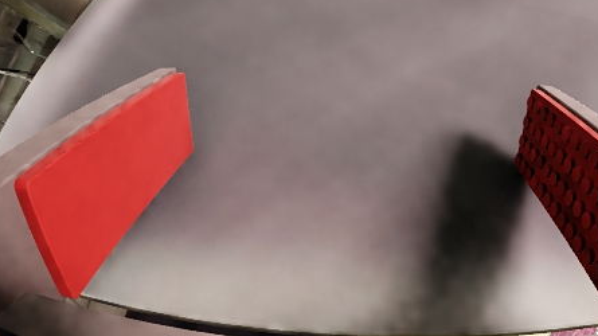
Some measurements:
Give the along-axis distance from the fingertip plane to point (x=418, y=4). -> 5.5 cm.
fingertips to point (x=242, y=26), forward component along the gripper's pointing direction only? -> 3.7 cm.
sideways + vertical offset from gripper axis to point (x=418, y=4) -> 2.4 cm right, 2.3 cm up.
Is point (x=242, y=26) left or right of the gripper, and by how much? -> 4.1 cm left.
